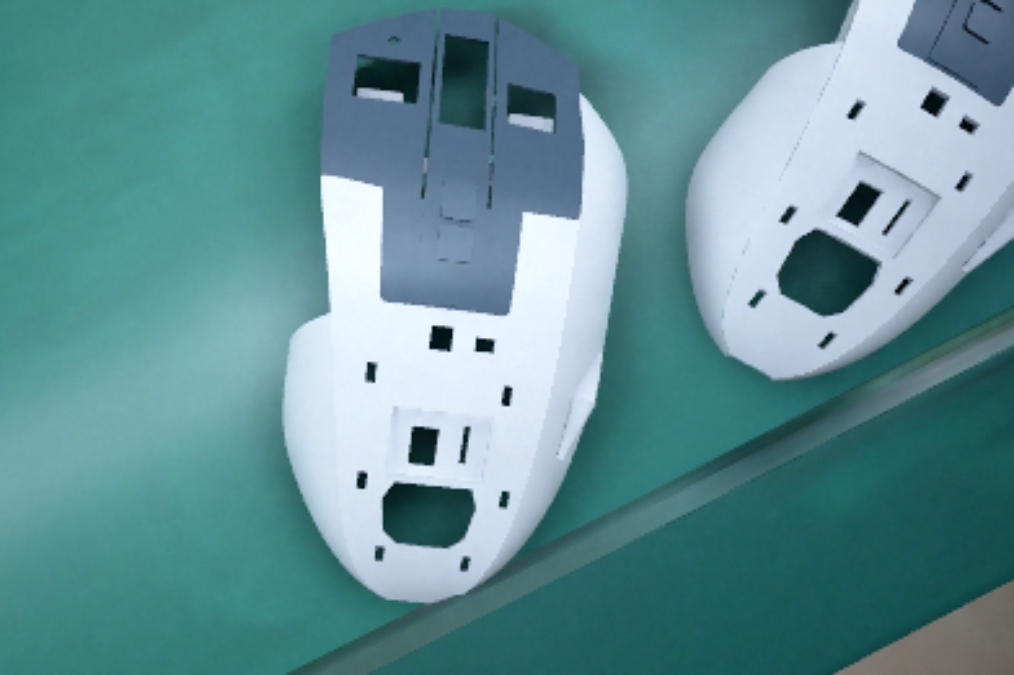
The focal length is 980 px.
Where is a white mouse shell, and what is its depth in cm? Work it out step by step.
Pixel: (785, 166)
Edges: (797, 54), (977, 263)
Size in pixels = √((977 - 797)² + (263 - 54)²) = 276 px
Actual size ≈ 5.5 cm
Distance = focal length × actual size / size in pixels = 980 × 5.5 / 276 = 19.5 cm
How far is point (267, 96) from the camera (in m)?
0.206
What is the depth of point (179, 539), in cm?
20.2
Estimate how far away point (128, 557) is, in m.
0.201
